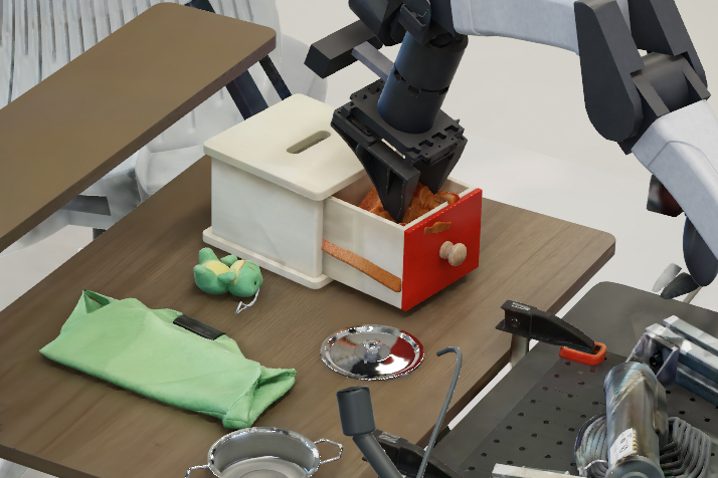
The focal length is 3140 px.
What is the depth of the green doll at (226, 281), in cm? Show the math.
Real size ≈ 6.8 cm
Endpoints: (194, 270), (258, 292)
Apparent size = sqrt((258 - 194)^2 + (292 - 270)^2) = 68 px
Depth = focal length * real size / apparent size = 3140 * 6.8 / 68 = 314.0 cm
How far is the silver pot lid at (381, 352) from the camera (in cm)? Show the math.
Real size ≈ 9.8 cm
Endpoints: (319, 352), (424, 352)
Apparent size = 424 - 319 = 105 px
Depth = focal length * real size / apparent size = 3140 * 9.8 / 105 = 293.1 cm
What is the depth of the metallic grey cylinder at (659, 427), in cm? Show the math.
Real size ≈ 10.4 cm
Endpoints: (593, 417), (706, 435)
Apparent size = sqrt((706 - 593)^2 + (435 - 417)^2) = 114 px
Depth = focal length * real size / apparent size = 3140 * 10.4 / 114 = 286.5 cm
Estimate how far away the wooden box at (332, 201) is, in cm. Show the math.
Real size ≈ 29.2 cm
Endpoints: (203, 145), (478, 265)
Apparent size = sqrt((478 - 203)^2 + (265 - 145)^2) = 300 px
Depth = focal length * real size / apparent size = 3140 * 29.2 / 300 = 305.6 cm
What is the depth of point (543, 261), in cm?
311.4
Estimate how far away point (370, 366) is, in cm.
292.6
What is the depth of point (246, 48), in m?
3.21
